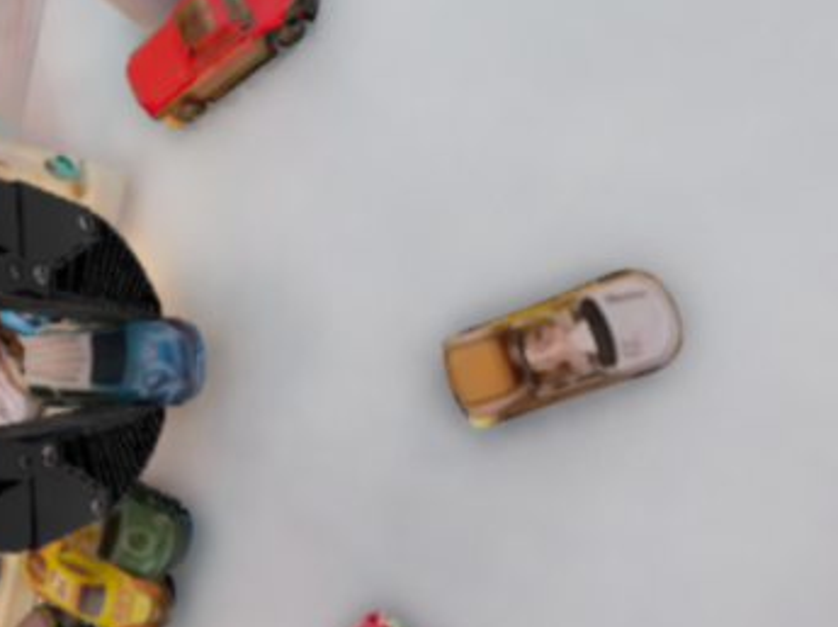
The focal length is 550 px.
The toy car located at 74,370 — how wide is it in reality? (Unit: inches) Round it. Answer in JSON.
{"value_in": 1}
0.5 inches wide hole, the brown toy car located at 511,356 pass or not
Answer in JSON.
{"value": false}
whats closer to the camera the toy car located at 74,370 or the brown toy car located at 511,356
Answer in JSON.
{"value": "brown toy car"}
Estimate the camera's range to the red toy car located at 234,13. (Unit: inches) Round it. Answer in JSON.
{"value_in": 7}
